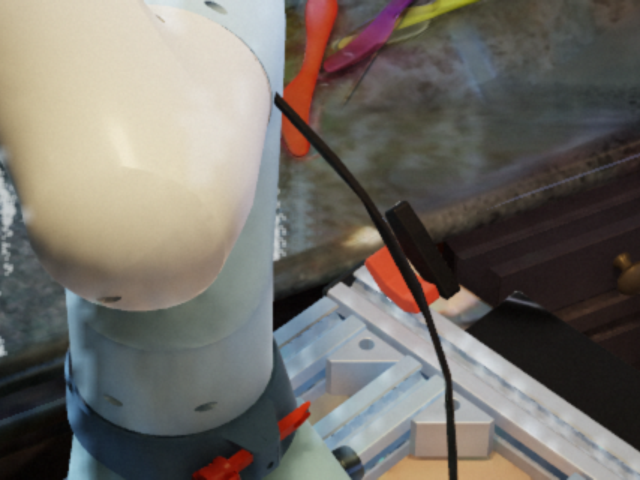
**Distance of the purple plastic knife located at (373, 41) relative to the yellow plastic utensil located at (414, 12)?
(1) 0.05 meters (2) 0.07 meters (3) 0.03 meters (4) 0.11 meters**
1

**Length of the straight line joining the point at (221, 132) and the point at (502, 408)?
(1) 0.31 meters (2) 0.45 meters**
2

**Tell me how far into the scene the purple plastic knife located at (373, 41) sits, measured from the camera.
(1) 1.00 meters (2) 3.49 meters (3) 0.53 meters (4) 1.86 meters**
4

**what is distance of the point at (340, 201) to the camera
(1) 1.76 meters (2) 1.25 meters (3) 0.63 meters (4) 0.89 meters**
1

**Give the depth of the yellow plastic utensil located at (414, 12) relative to the camera.
(1) 0.39 meters (2) 0.86 meters (3) 1.89 meters (4) 4.15 meters**
3

